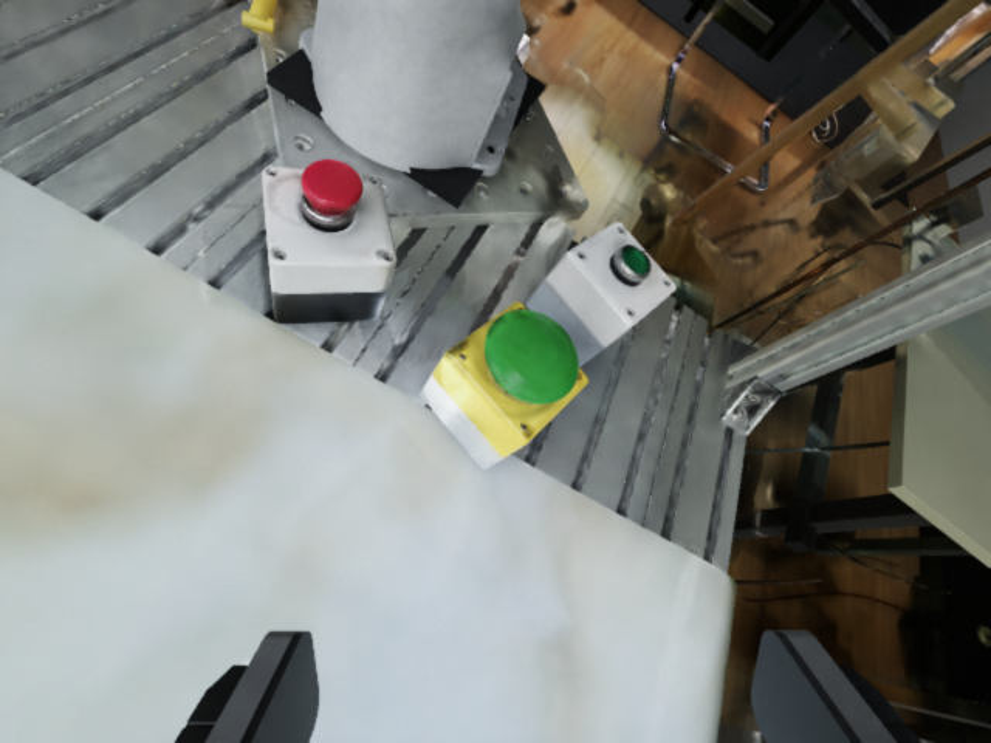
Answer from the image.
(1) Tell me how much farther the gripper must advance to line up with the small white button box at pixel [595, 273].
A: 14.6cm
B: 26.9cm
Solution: B
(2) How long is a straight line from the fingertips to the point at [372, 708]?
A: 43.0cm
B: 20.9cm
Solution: B
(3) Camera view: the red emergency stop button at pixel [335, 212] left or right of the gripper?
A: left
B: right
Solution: A
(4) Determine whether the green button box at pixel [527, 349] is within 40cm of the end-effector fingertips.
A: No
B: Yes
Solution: B
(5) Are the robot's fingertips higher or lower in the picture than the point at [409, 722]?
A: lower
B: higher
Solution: B
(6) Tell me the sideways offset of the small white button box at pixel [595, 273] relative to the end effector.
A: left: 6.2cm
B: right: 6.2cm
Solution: B
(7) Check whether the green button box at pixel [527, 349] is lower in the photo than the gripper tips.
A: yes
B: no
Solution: B
